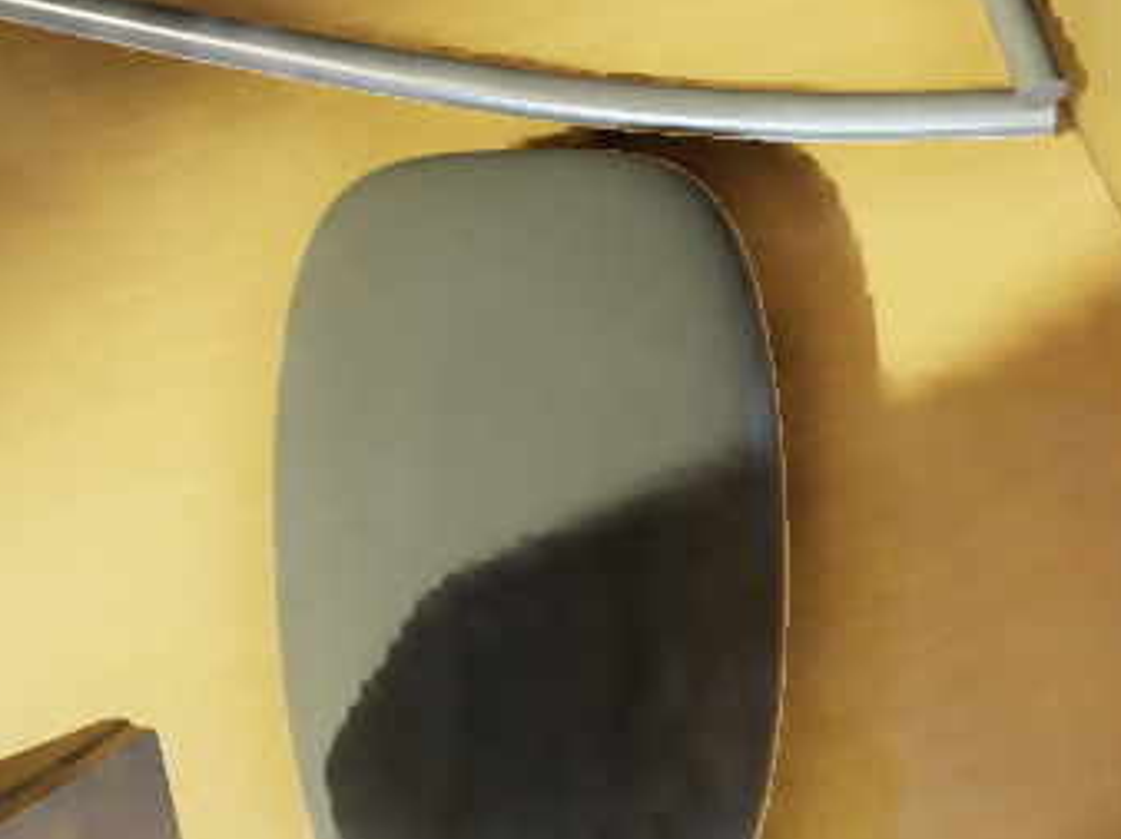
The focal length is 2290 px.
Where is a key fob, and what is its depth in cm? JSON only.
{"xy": [572, 698], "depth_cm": 13.6}
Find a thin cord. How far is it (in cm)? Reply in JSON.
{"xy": [479, 94], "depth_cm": 16.3}
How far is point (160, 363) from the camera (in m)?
0.159
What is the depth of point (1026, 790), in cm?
14.9
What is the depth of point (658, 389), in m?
0.144
